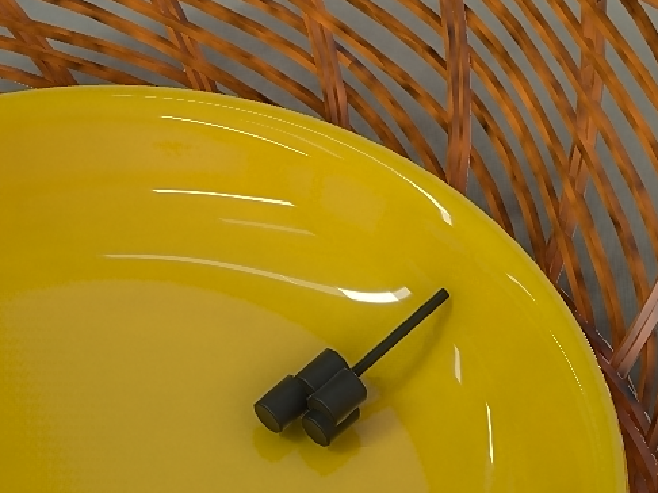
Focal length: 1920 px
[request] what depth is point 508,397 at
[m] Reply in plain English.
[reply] Point 508,397 appears at a camera distance of 0.397 metres.
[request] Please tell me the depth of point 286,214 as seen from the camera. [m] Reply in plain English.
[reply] In this image, the depth of point 286,214 is roughly 0.430 metres.
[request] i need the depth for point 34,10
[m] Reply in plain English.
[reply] Judging by eye, point 34,10 is 0.497 metres from the camera.
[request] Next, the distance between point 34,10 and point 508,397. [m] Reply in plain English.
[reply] The actual distance between point 34,10 and point 508,397 is close to 0.177 metres.
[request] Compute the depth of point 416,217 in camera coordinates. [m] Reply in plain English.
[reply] From where the picture was taken, point 416,217 is about 0.416 metres away.
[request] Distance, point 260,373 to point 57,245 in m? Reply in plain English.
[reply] Between point 260,373 and point 57,245, the distance is 0.056 metres.
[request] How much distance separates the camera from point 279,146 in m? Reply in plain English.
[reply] From the lens, point 279,146 is about 0.427 metres away.
